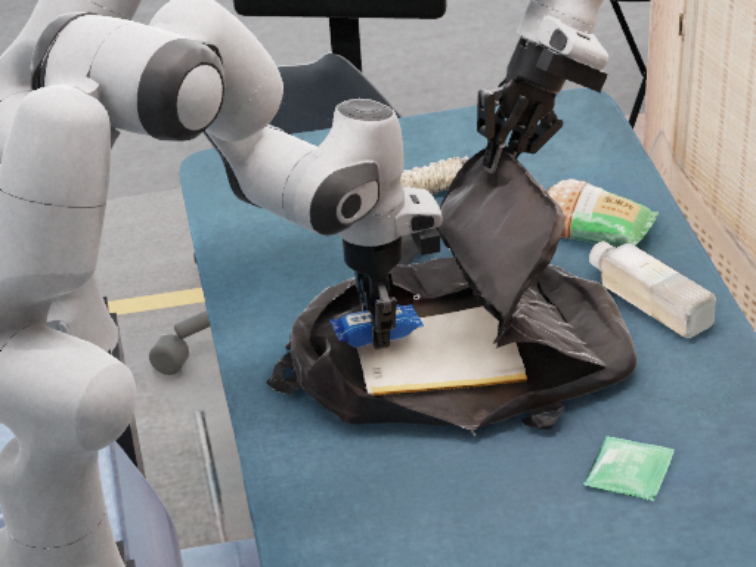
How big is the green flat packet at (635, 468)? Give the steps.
Actual size ≈ 8.6 cm
Endpoints: (595, 459), (664, 475)
Apparent size = √((664 − 595)² + (475 − 459)²) = 71 px
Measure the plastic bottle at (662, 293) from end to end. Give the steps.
Actual size ≈ 18.2 cm
Endpoints: (601, 254), (712, 324)
Apparent size = √((712 − 601)² + (324 − 254)²) = 131 px
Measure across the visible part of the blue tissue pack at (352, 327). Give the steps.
Actual size ≈ 4.5 cm
Endpoints: (349, 314), (357, 346)
Apparent size = √((357 − 349)² + (346 − 314)²) = 33 px
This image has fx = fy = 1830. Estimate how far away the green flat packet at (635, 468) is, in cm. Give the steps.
Depth = focal length × actual size ÷ apparent size = 1830 × 8.6 ÷ 71 = 221.7 cm
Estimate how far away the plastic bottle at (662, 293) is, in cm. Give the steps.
Depth = focal length × actual size ÷ apparent size = 1830 × 18.2 ÷ 131 = 254.2 cm
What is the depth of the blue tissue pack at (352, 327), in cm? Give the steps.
Depth = focal length × actual size ÷ apparent size = 1830 × 4.5 ÷ 33 = 249.5 cm
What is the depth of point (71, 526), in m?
1.949
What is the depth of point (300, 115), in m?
3.525
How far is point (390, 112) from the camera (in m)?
2.217
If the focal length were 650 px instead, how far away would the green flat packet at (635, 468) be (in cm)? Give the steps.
Depth = focal length × actual size ÷ apparent size = 650 × 8.6 ÷ 71 = 78.7 cm
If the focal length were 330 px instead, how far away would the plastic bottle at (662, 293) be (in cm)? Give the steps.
Depth = focal length × actual size ÷ apparent size = 330 × 18.2 ÷ 131 = 45.8 cm
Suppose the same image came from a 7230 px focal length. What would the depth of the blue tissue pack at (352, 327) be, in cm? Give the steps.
Depth = focal length × actual size ÷ apparent size = 7230 × 4.5 ÷ 33 = 985.9 cm
